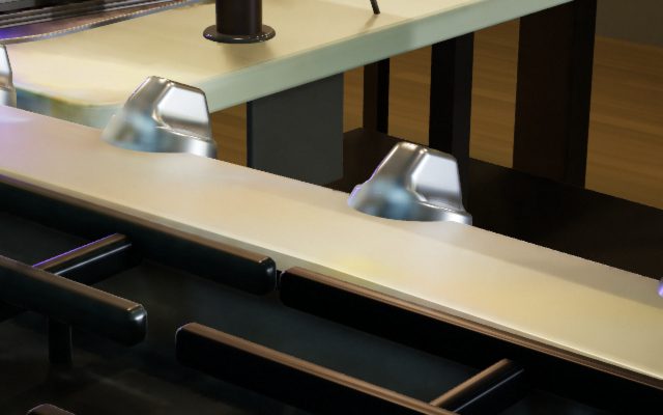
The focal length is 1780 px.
is point x=449, y=376 nearer to camera compared to the stove knob at x=172, y=114
Options: No | Yes
Answer:
Yes
is point x=582, y=144 nearer to camera compared to point x=433, y=385
Options: Yes | No
Answer:
No
is point x=646, y=264 nearer to camera compared to point x=4, y=178
Options: Yes | No
Answer:
No
is point x=414, y=224 nearer to camera compared to point x=568, y=83
Options: Yes | No
Answer:
Yes
Can you measure the stove knob at x=172, y=114 to point x=414, y=224?
Options: 507 mm | 967 mm | 140 mm | 266 mm
Answer:
140 mm
